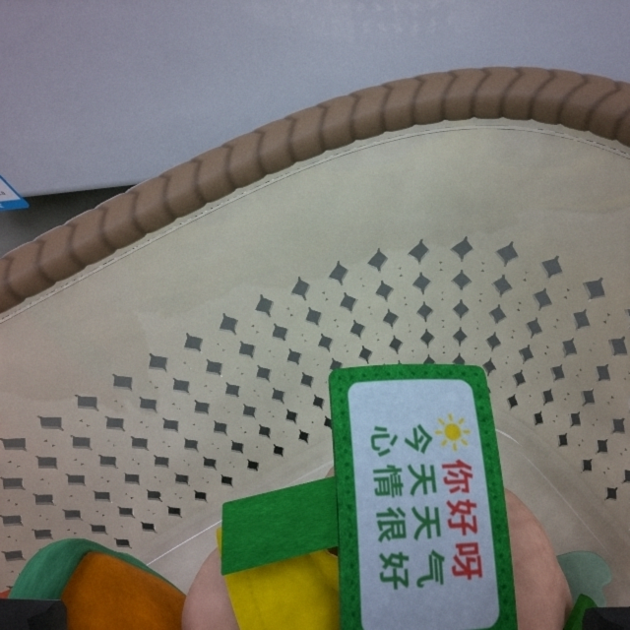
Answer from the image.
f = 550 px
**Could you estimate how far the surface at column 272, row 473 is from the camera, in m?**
0.239

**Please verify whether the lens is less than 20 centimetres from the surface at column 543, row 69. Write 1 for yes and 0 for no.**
1

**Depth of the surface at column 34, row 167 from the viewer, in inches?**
12.4

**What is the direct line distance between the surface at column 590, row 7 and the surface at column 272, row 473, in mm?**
228

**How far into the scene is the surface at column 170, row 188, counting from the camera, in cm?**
13.0

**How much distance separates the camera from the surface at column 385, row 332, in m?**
0.202

